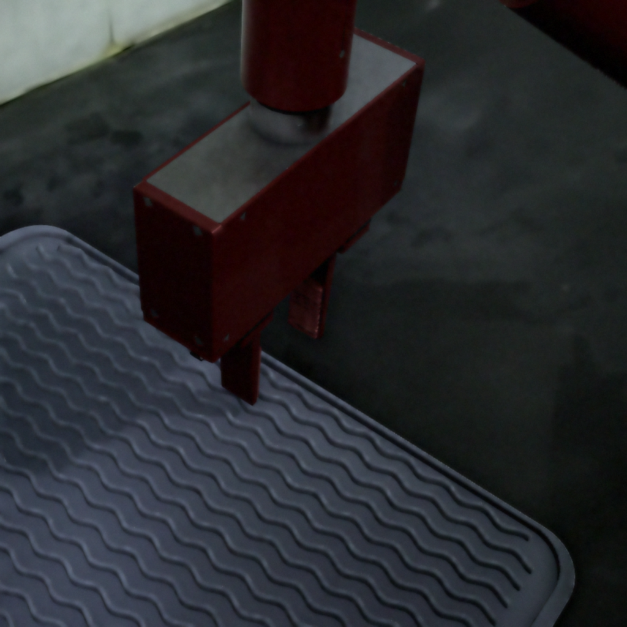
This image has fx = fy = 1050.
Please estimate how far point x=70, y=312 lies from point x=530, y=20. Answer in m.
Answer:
0.313
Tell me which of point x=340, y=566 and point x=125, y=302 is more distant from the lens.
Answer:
point x=125, y=302
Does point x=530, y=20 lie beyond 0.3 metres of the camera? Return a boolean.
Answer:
True
